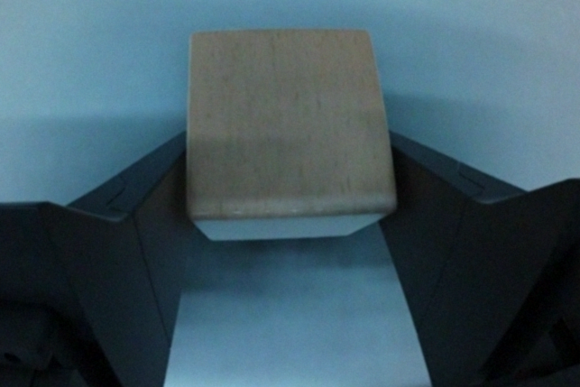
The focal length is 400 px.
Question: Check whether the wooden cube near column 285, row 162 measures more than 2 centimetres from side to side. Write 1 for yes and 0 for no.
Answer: 1

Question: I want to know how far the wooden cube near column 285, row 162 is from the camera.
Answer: I'd say 8.2 centimetres.

